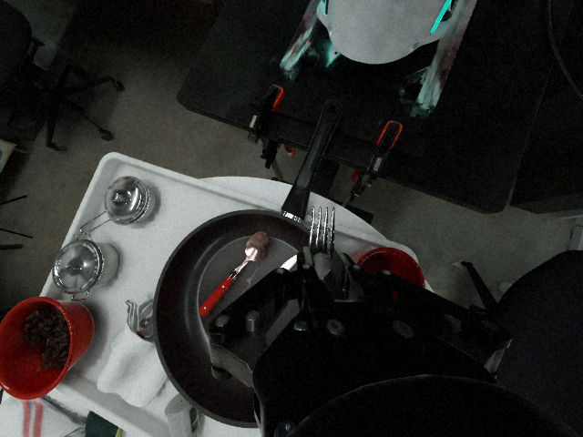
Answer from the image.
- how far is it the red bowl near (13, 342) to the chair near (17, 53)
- approximately 150.2cm
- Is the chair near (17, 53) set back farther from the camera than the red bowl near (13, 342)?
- yes
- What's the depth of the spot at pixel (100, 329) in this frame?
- approximately 34.3cm
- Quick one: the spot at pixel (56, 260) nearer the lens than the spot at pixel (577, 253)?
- yes
